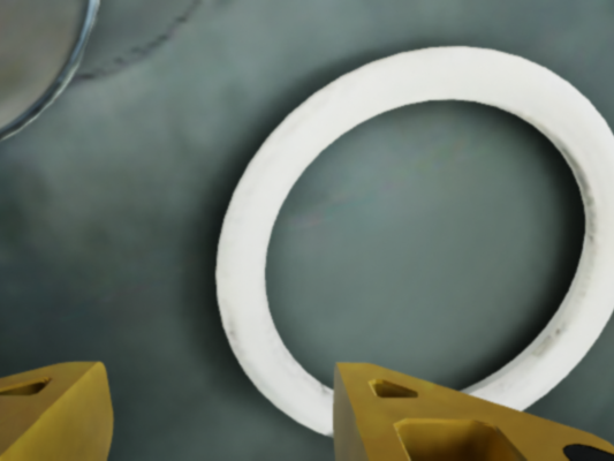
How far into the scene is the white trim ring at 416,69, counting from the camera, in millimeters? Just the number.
117
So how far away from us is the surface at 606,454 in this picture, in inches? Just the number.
2.5
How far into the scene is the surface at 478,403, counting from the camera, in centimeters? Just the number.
7.5
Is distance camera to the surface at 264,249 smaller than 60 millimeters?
No.
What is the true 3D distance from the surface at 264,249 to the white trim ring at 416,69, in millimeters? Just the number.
44
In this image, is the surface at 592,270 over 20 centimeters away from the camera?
No.
